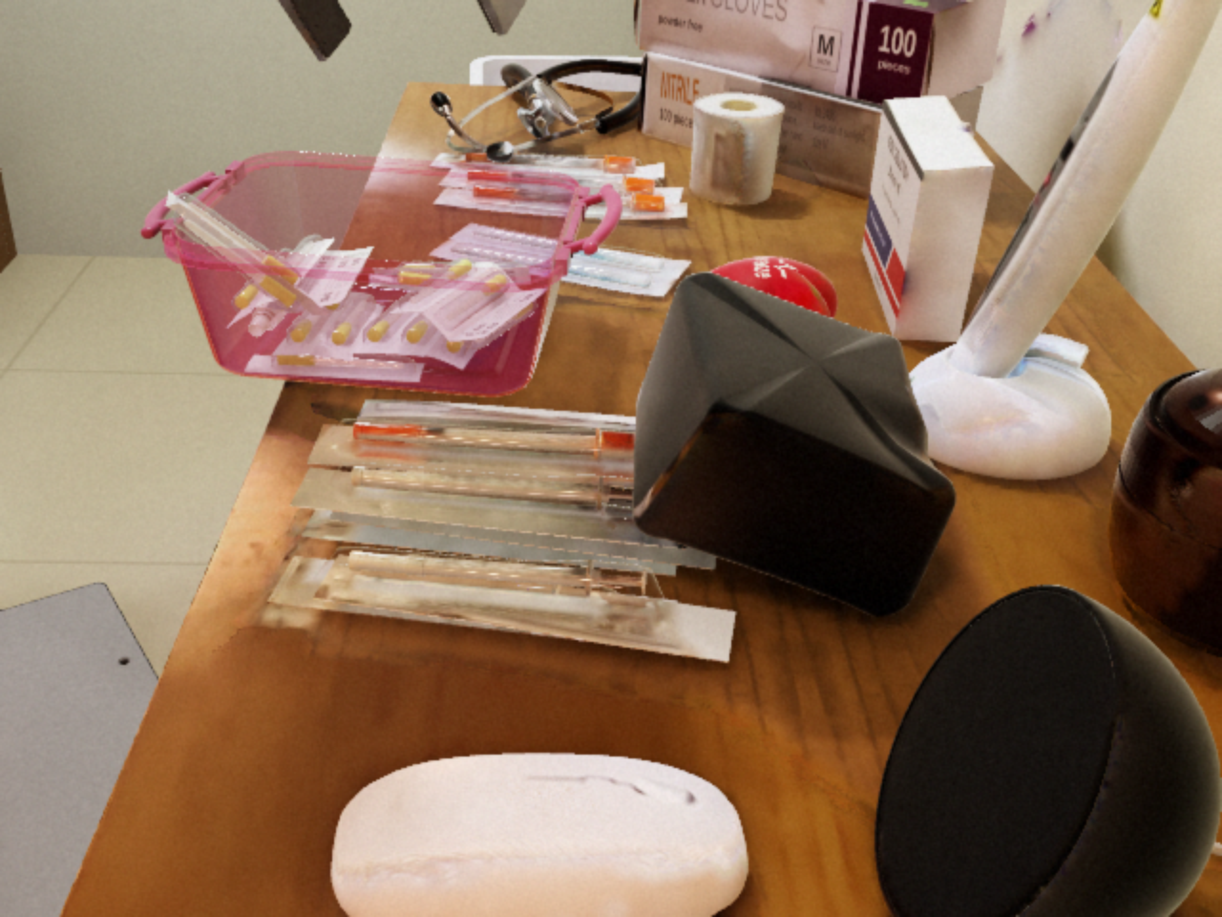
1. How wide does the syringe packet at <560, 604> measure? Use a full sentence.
From the image, the width of the syringe packet at <560, 604> is estimated at 25 millimetres.
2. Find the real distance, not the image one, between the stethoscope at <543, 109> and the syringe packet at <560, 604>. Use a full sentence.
The stethoscope at <543, 109> and the syringe packet at <560, 604> sit about 548 millimetres from each other.
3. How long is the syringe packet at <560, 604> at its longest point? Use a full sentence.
The actual length of the syringe packet at <560, 604> is close to 143 millimetres.
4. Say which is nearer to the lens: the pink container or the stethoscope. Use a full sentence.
Comparing the pink container and the stethoscope, the smaller distance from the camera belongs to the pink container.
